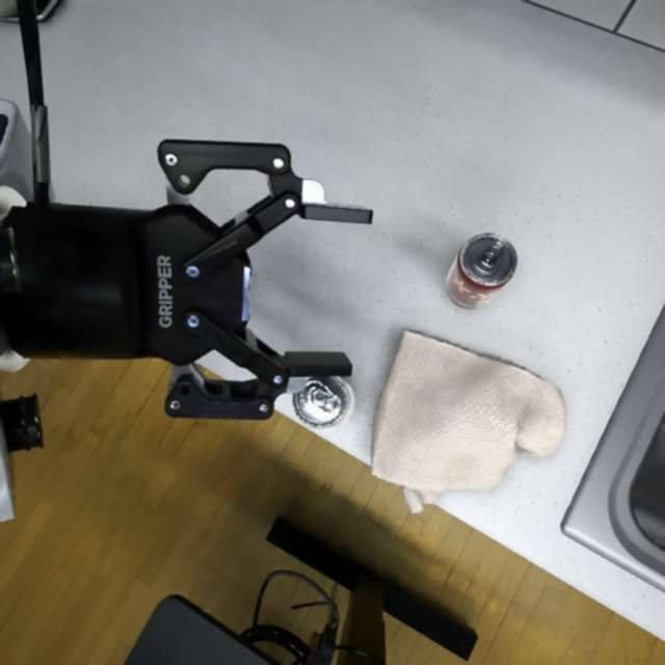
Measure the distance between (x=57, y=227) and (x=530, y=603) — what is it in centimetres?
147.2

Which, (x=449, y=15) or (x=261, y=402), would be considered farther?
(x=449, y=15)

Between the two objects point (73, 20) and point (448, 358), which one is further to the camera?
point (73, 20)

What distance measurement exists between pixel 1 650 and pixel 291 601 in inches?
35.42

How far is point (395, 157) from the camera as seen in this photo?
58.3cm

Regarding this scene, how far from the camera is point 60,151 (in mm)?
636

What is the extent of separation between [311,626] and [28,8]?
1476 mm

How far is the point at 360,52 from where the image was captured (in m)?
0.62

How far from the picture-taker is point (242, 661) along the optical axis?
1.750 ft

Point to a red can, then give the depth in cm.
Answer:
(483,255), 44.3 cm

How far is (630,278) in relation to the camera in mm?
527

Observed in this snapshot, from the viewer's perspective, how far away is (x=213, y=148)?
0.662ft

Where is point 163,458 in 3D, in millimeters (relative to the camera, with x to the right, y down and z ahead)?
(-529, 395, 1419)

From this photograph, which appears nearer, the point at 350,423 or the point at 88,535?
the point at 350,423

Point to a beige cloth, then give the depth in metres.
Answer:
(462, 439), 0.459 metres

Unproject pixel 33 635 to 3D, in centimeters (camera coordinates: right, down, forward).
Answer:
(-89.9, 91.2, 136.4)

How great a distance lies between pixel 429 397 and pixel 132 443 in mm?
1236

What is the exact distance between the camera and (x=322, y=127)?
0.60 m

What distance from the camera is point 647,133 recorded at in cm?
55.5
